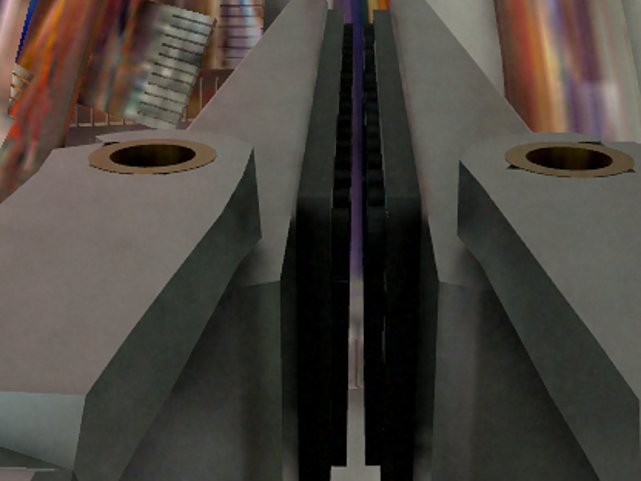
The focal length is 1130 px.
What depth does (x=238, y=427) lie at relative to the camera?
53 millimetres

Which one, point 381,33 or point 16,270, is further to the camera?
point 381,33

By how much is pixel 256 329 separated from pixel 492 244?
0.45 inches

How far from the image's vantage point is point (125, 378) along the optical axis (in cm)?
3.5

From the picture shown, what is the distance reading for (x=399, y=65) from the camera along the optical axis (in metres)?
0.10

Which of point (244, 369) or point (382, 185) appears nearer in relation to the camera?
point (244, 369)

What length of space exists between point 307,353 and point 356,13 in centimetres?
8.8

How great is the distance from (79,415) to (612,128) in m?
0.12

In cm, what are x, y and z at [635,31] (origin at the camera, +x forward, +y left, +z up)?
(15.2, -4.2, 2.8)

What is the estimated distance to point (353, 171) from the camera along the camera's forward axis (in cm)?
14.1

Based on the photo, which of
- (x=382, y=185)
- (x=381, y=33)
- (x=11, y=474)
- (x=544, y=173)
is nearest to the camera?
(x=11, y=474)

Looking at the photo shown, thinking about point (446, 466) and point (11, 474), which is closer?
point (11, 474)

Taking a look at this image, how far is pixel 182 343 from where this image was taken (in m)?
0.04

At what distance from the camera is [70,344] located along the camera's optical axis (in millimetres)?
34

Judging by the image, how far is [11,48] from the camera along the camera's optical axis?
140mm

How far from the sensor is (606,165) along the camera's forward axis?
5.4 centimetres

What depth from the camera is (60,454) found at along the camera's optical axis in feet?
0.10

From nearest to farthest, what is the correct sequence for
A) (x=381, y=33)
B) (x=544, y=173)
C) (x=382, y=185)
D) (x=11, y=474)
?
(x=11, y=474)
(x=544, y=173)
(x=382, y=185)
(x=381, y=33)

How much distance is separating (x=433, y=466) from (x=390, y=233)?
16mm

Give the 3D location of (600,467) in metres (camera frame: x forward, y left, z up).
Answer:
(0.034, -0.009, -0.007)

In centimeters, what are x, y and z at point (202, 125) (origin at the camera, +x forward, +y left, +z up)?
(7.7, 0.8, 0.8)

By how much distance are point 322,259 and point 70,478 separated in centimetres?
3.6
